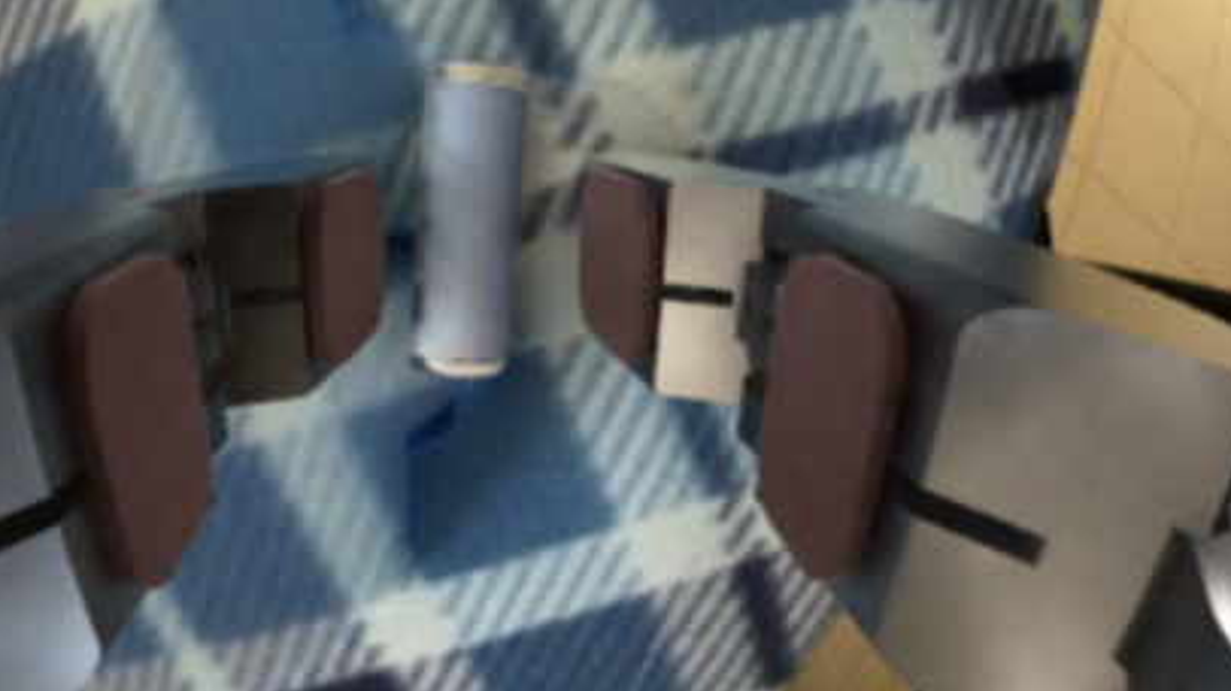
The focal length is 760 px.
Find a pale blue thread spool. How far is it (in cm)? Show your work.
Position in the image: (459, 219)
Endpoints: (454, 375), (479, 60)
Size in the image = √((479 - 454)² + (375 - 60)²) = 316 px
Physical size ≈ 6.3 cm
Distance from the camera = focal length · physical size / size in the image = 760 · 6.3 / 316 = 15.2 cm
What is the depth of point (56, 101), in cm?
14.9
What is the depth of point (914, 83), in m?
0.161
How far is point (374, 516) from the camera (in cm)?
18.3
